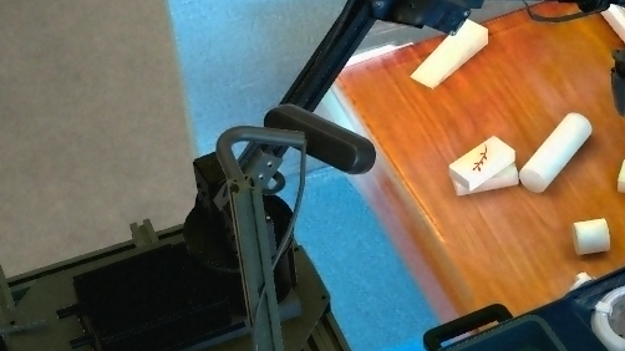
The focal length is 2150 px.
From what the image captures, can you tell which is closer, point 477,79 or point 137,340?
point 137,340

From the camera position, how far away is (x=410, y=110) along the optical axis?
2159 mm

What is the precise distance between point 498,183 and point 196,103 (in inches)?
17.35

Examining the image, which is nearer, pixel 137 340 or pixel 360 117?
pixel 137 340

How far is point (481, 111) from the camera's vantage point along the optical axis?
2.149 m

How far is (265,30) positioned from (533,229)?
464 millimetres

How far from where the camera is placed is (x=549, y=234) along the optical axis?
6.627 ft

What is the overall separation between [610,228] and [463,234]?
13.8cm

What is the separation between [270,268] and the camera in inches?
62.24

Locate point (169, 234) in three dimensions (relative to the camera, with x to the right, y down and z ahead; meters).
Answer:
(-0.138, 0.057, 2.086)

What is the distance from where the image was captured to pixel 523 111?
214.4cm

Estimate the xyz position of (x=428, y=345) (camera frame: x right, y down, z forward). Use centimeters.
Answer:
(10.3, 15.0, 189.1)

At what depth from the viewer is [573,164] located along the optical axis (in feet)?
6.837

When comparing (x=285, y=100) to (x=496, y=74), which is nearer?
(x=285, y=100)

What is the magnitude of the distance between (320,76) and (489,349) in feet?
0.947

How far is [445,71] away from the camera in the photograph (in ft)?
7.171

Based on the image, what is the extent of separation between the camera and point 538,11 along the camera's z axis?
88.60 inches
